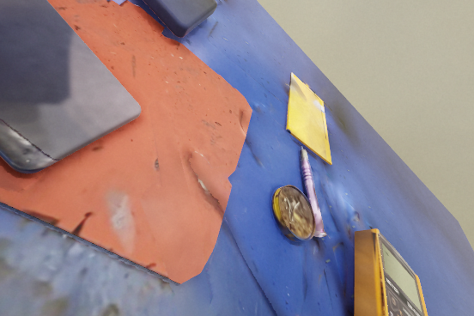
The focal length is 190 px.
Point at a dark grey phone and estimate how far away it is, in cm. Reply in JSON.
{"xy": [3, 46], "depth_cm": 10.3}
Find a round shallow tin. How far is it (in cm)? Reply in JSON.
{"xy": [287, 218], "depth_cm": 17.5}
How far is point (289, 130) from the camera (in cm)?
25.9
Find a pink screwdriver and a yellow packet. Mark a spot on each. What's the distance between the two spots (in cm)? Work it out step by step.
Pink screwdriver: pixel (308, 173), depth ~ 22.8 cm
Yellow packet: pixel (301, 118), depth ~ 30.0 cm
Offset in the image plane ~ 8.2 cm
Depth offset = 30.0 - 22.8 = 7.2 cm
Straight-line distance = sqrt(offset in the image plane**2 + depth offset**2) = sqrt(8.2**2 + 7.2**2) = 10.9 cm
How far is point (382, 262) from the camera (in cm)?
20.1
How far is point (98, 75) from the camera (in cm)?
12.8
